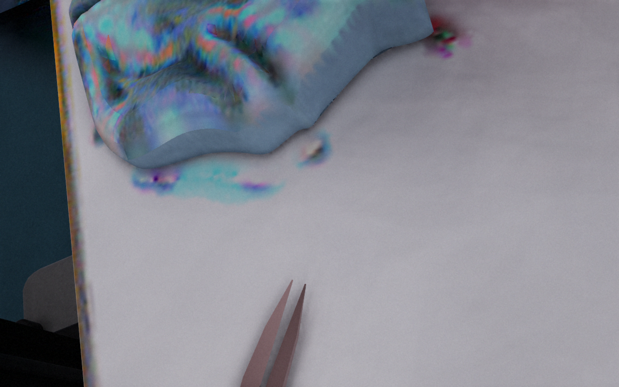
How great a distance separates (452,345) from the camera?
0.161 meters

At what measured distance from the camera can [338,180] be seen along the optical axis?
0.623ft

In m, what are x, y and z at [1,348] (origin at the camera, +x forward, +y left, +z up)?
(0.668, 0.314, -0.157)

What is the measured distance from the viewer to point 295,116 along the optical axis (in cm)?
19.1

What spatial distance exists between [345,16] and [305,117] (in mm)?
31

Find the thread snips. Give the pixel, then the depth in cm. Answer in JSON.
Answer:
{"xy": [260, 358], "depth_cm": 17.1}

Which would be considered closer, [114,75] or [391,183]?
[391,183]

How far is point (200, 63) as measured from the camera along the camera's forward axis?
194mm

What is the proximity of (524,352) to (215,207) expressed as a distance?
0.322ft

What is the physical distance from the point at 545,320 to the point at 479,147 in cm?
4.9

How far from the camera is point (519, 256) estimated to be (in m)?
0.164

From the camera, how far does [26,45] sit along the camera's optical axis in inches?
58.57

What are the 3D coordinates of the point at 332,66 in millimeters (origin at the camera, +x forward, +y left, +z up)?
(188, -7, 37)

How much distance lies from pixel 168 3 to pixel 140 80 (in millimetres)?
26

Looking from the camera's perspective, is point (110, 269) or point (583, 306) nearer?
point (583, 306)

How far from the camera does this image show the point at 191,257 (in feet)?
0.650

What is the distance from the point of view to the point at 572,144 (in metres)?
0.169
